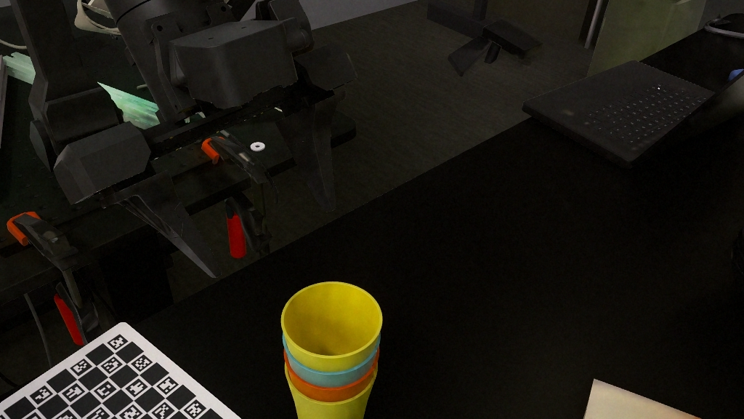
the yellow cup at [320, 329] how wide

3.1 in.

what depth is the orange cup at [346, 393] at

18.5 in.

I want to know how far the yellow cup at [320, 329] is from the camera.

20.4 in.

